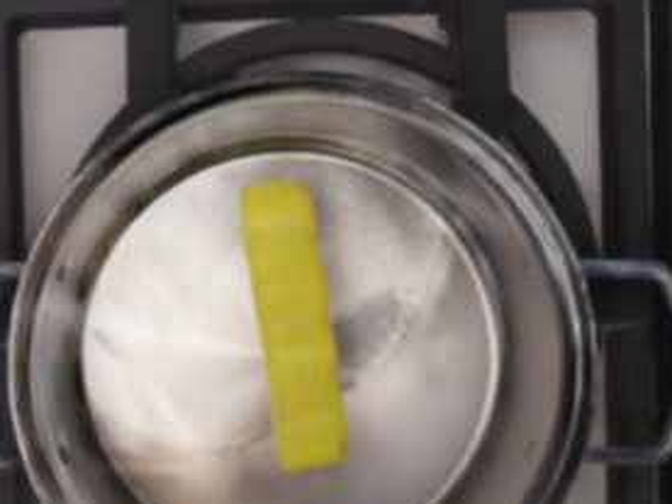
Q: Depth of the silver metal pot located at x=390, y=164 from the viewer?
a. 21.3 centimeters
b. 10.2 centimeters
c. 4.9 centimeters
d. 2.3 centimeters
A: a
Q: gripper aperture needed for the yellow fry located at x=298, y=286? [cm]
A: 1.3 centimeters
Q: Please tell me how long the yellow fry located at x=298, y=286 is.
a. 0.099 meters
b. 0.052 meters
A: b
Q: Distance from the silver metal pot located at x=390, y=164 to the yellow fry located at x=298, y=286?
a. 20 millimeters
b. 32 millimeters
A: b
